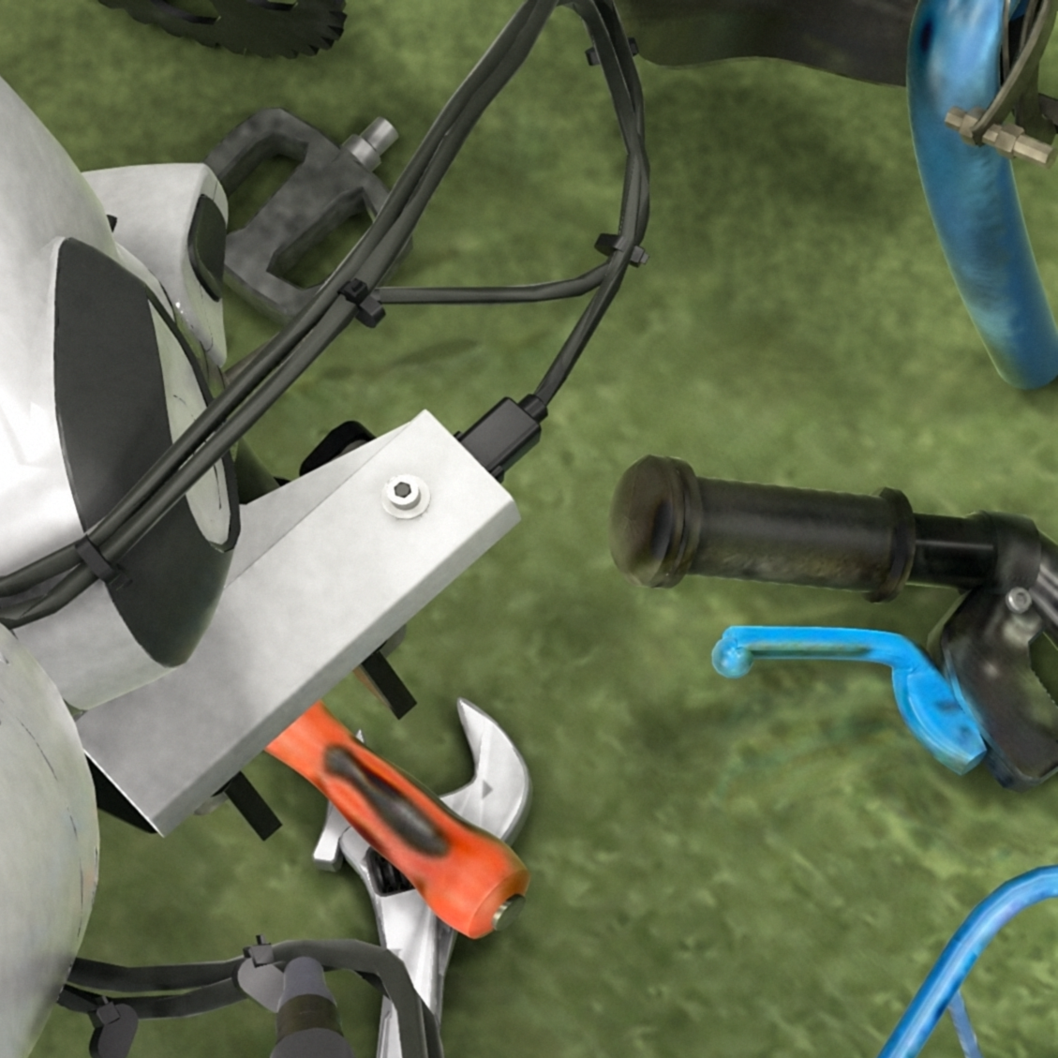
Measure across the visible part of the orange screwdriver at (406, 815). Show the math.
Physical span ≈ 2.6 cm
Endpoints: (374, 849), (431, 791)
Span in pixels = √((431 - 374)² + (849 - 791)²) = 81 px
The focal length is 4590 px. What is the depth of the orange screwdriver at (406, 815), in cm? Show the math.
Depth = focal length · physical span / span in pixels = 4590 · 2.6 / 81 = 147.3 cm
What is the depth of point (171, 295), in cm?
125.0
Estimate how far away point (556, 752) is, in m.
1.524
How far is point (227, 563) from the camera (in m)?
1.144
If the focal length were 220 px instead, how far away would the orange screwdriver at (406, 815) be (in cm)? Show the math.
Depth = focal length · physical span / span in pixels = 220 · 2.6 / 81 = 7.1 cm
